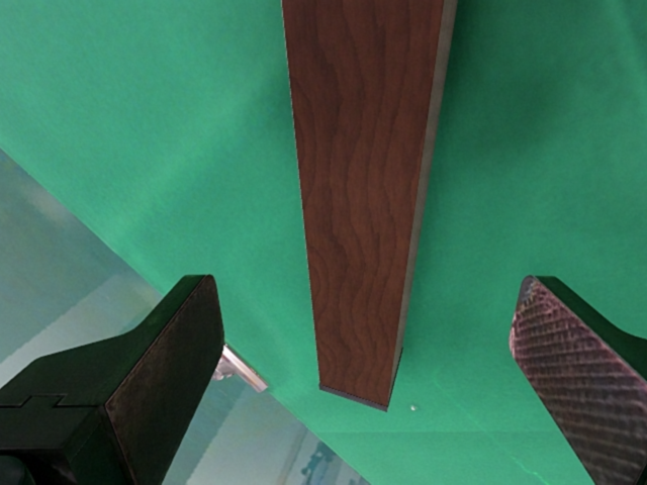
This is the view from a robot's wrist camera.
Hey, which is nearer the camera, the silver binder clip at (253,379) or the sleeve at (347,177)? sleeve
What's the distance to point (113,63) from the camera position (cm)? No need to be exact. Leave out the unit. 18
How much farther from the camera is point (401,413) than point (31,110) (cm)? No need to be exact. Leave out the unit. 5
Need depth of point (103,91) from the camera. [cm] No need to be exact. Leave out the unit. 19
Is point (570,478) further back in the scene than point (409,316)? Yes.
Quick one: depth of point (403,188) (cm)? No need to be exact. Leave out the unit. 11
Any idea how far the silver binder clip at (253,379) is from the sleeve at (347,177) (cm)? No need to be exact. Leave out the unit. 28
